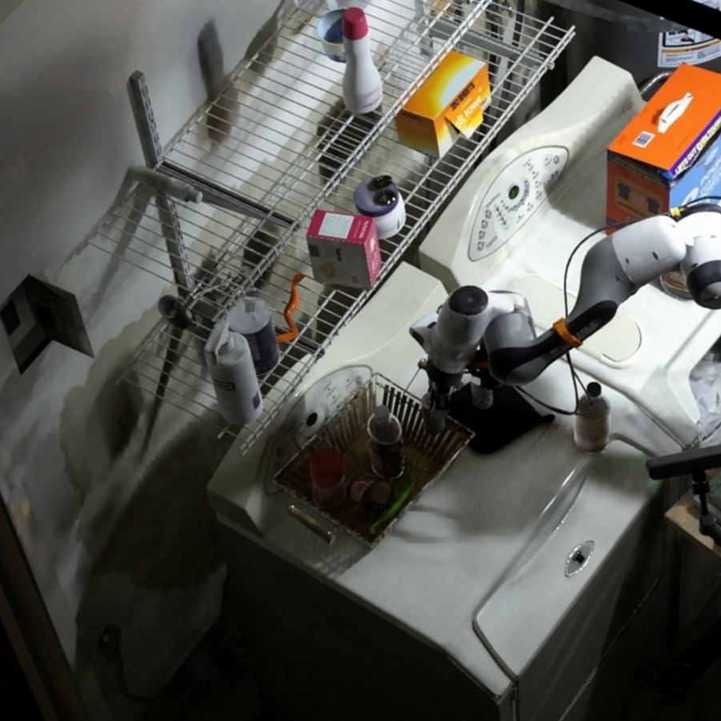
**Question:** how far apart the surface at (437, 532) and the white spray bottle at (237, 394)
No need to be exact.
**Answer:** roughly 0.5m

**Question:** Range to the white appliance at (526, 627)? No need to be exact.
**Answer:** roughly 4.3m

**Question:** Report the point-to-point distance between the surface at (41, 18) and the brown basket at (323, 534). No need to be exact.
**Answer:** roughly 1.2m

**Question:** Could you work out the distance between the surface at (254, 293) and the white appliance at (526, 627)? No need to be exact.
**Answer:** roughly 0.9m

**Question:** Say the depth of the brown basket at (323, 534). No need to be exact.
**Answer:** roughly 4.2m

